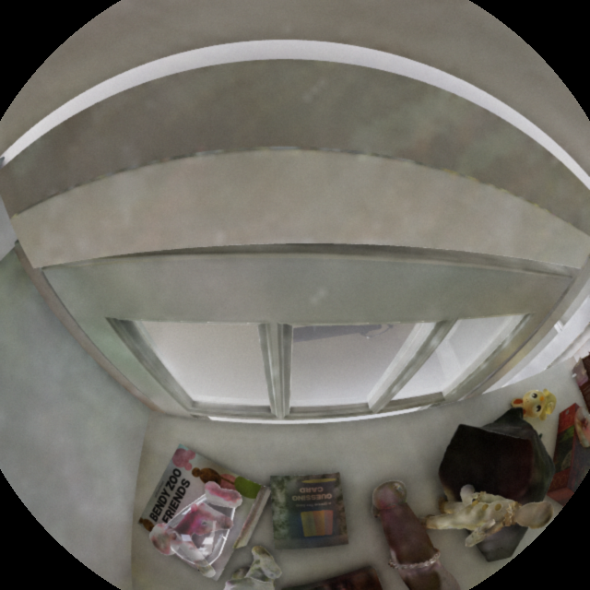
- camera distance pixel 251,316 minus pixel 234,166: 5.9 cm.
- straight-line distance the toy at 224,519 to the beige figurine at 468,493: 28.0 cm.
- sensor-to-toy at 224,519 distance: 16.6 cm.
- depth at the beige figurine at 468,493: 15.0 cm.
